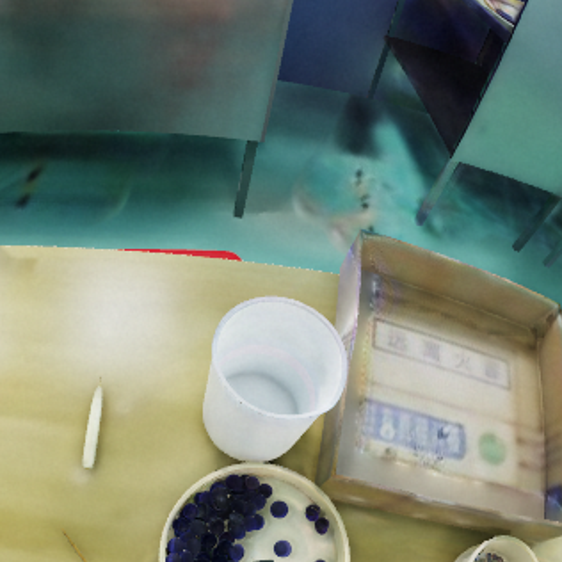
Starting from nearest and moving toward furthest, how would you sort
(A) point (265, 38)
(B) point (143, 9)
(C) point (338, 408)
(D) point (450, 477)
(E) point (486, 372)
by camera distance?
(C) point (338, 408) < (D) point (450, 477) < (E) point (486, 372) < (B) point (143, 9) < (A) point (265, 38)

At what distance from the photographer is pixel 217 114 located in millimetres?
1341

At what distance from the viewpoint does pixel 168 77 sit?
4.019 ft

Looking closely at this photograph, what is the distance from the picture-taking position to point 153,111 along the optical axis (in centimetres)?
130.6

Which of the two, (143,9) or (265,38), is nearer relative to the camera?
(143,9)

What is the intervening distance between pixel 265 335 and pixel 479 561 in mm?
353

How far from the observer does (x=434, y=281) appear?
638 millimetres

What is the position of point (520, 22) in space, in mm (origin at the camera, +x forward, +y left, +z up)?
(1198, -740, 793)

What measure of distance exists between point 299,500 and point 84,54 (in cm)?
120.0

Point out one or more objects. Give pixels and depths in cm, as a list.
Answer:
- cardboard box (452, 360): 59.3 cm
- white plastic cup (276, 376): 51.7 cm

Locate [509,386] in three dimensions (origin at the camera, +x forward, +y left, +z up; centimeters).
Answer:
(59.2, -31.4, -12.2)

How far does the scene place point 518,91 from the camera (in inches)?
54.77

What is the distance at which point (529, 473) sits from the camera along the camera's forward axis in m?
0.524

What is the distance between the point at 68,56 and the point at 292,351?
3.594ft

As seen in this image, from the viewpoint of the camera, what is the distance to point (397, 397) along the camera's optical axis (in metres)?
0.541

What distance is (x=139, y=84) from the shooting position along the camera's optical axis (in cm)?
123.0

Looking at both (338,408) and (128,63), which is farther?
(128,63)

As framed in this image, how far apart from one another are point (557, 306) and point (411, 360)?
0.831 feet
